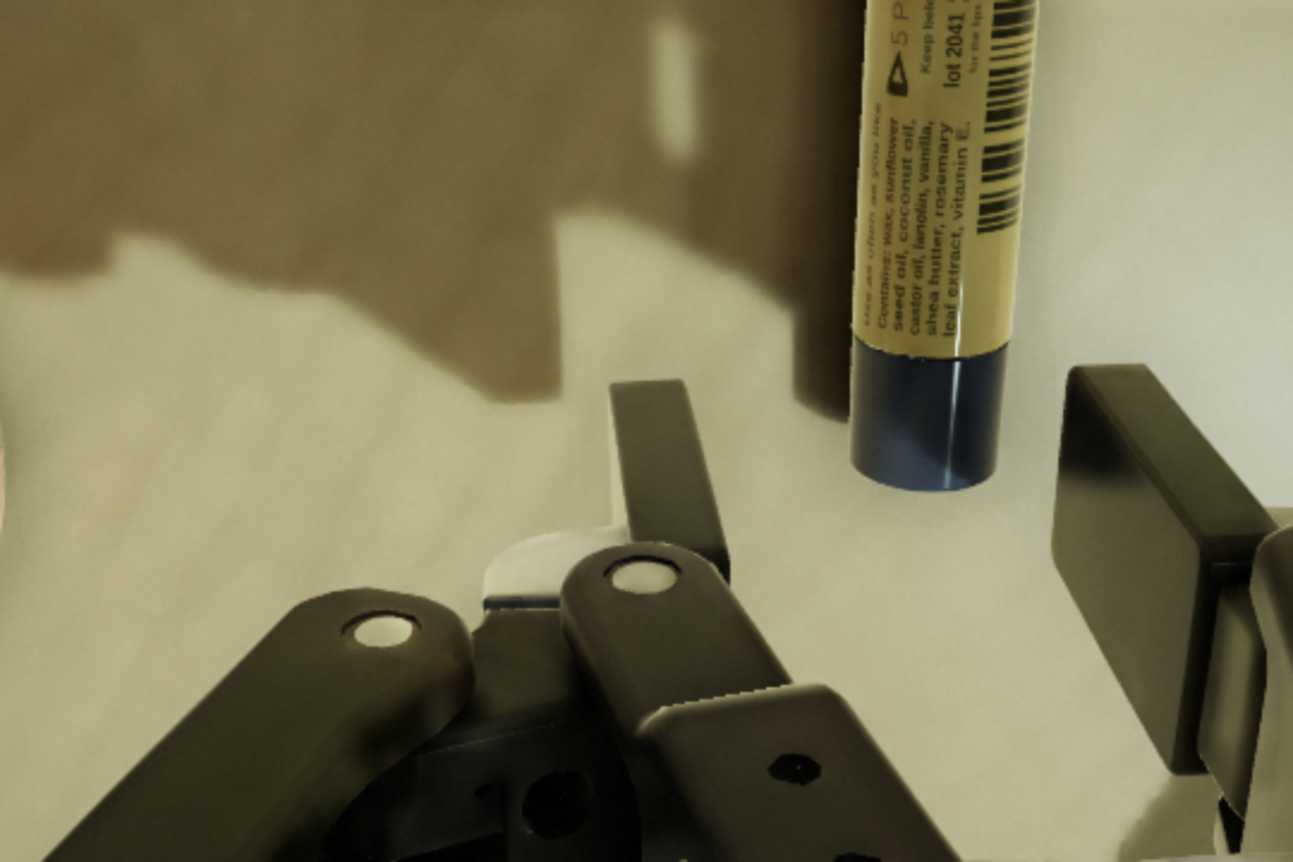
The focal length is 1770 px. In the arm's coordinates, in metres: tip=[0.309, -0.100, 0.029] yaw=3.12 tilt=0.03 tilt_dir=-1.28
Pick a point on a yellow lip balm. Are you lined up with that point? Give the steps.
Yellow lip balm: pixel (920, 70)
Spot straight below the gripper: (833, 381)
Gap right in the picture ≈ 0.004 m
Gap up in the picture ≈ 0.037 m
Picture right, in the arm's axes = (cos(yaw), sin(yaw)) = (cos(3.12), sin(3.12)) = (-1.000, 0.022)
Picture up, in the arm's axes = (-sin(yaw), cos(yaw)) = (-0.022, -1.000)
Move = gap right × picture right + gap up × picture up = 0.004 × (-1.000, 0.022) + 0.037 × (-0.022, -1.000) = (-0.005, -0.037) m
Target = tip + move = (0.309, -0.100) + (-0.005, -0.037) = (0.304, -0.137) m
Distance to move = √((-0.005)² + (-0.037)²) = 0.037 m
Lined up (within 0.02 m)? 0.037 ≥ 0.02, so no
